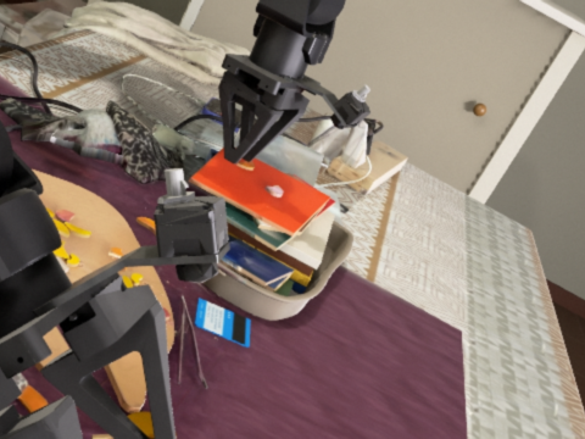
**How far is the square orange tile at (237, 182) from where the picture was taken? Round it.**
It's 94 centimeters away.

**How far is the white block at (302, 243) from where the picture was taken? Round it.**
It's 92 centimeters away.

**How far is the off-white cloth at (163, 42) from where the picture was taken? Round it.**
It's 144 centimeters away.

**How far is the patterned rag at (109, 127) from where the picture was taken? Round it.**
It's 99 centimeters away.

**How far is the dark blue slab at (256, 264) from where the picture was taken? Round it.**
It's 86 centimeters away.

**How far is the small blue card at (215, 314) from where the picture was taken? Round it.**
It's 82 centimeters away.

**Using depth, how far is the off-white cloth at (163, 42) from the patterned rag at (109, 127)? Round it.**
48 centimeters

